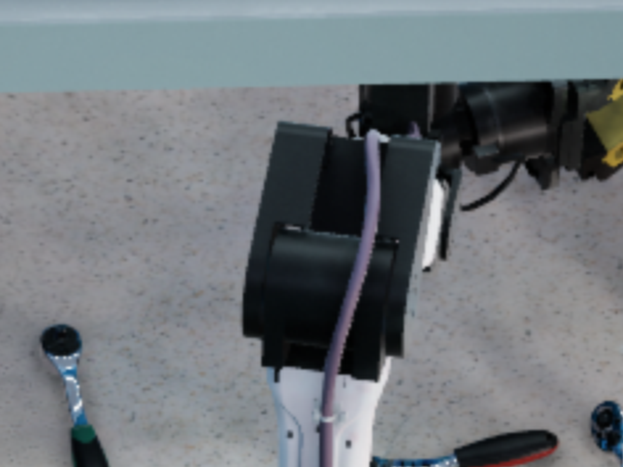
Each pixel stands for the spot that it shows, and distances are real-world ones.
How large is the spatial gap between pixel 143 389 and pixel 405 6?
3.725ft

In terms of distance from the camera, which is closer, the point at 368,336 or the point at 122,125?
the point at 368,336

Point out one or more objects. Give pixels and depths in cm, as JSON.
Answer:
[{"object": "ratchet wrench", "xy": [85, 460], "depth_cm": 245.3}]

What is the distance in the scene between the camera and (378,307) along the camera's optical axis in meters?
2.051

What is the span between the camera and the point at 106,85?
143.0 cm

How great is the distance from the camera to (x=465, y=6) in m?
1.406

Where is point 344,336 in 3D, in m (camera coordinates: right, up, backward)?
(0.018, -0.055, -2.053)

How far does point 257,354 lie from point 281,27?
1138 mm

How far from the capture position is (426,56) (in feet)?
4.659

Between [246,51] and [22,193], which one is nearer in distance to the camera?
[246,51]

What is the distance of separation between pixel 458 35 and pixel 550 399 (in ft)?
3.650

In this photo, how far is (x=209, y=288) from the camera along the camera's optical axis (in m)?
2.572

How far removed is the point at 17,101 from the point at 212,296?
23.1 centimetres

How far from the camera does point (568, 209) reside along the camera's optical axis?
8.572 feet

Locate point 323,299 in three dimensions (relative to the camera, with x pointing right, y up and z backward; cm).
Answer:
(0.6, -3.6, -205.5)

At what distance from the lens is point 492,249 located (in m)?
2.591

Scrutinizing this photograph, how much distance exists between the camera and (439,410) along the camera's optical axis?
2.501 metres

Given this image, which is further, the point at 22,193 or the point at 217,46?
the point at 22,193
